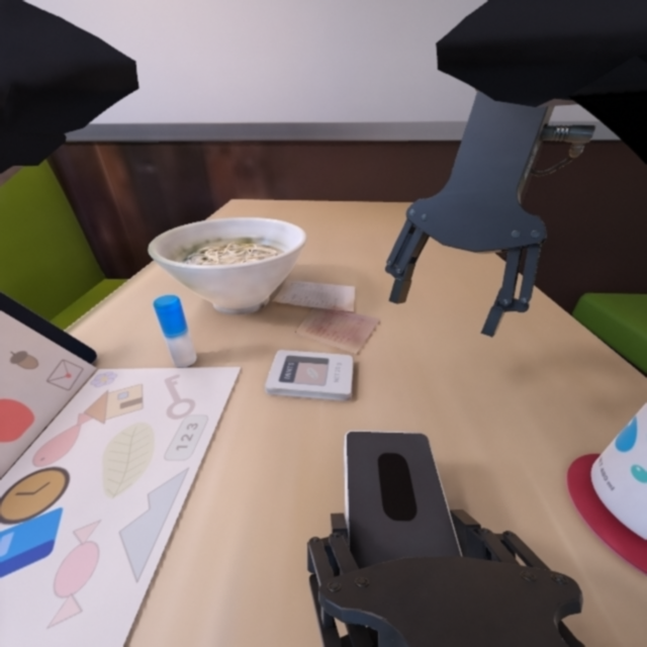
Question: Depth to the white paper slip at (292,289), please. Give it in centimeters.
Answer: About 50.4 cm

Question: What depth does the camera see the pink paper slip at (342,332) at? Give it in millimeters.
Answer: About 404 mm

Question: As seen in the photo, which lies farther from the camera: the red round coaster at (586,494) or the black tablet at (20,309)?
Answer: The black tablet

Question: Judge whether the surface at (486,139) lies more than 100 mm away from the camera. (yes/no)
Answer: Yes

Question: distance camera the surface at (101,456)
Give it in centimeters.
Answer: About 25.3 cm

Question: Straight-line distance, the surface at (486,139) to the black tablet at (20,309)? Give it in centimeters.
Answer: About 44.6 cm

